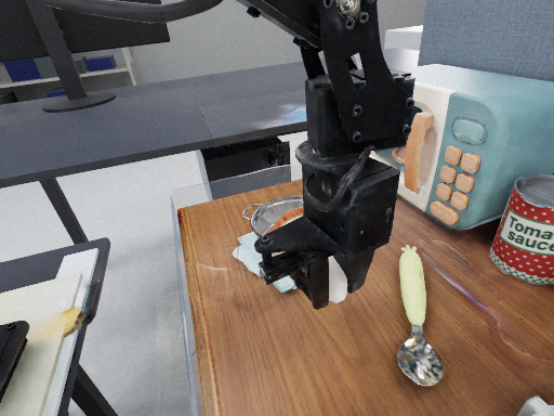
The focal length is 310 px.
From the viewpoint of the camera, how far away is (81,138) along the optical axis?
2.108 feet

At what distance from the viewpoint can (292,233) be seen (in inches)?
7.12

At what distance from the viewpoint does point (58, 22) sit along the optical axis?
84.0cm

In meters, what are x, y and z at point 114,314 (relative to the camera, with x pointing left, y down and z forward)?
(0.616, 0.403, 1.182)

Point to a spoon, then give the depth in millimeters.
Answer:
[420, 369], 231 millimeters

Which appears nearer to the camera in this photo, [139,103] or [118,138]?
[118,138]

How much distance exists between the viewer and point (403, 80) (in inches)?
5.52

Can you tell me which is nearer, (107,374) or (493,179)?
(493,179)

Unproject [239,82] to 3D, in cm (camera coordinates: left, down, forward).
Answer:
(11.8, -39.6, 99.0)

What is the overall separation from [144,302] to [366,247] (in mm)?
1247

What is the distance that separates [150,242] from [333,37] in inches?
62.36

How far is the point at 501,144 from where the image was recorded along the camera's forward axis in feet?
0.951

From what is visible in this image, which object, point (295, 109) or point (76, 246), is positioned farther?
point (295, 109)

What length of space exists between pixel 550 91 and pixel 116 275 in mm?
1491

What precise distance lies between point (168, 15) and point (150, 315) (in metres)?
1.211

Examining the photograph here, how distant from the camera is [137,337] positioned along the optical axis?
1.088m

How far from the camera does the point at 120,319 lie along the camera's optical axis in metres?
1.162

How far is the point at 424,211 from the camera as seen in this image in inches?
15.90
